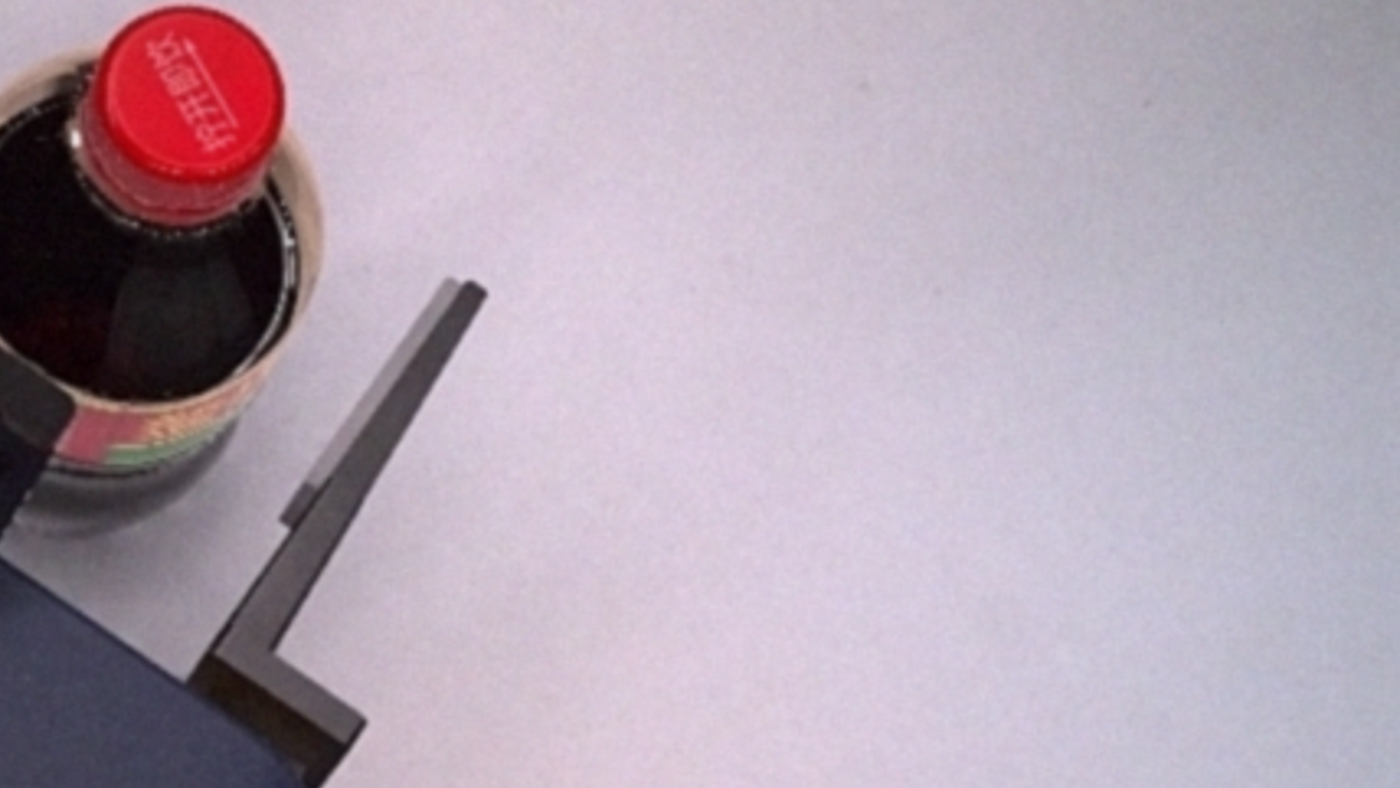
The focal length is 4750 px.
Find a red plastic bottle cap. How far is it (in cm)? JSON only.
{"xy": [184, 67], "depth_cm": 72.2}
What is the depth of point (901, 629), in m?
0.89
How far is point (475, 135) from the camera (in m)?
0.90
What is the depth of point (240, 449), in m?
0.88
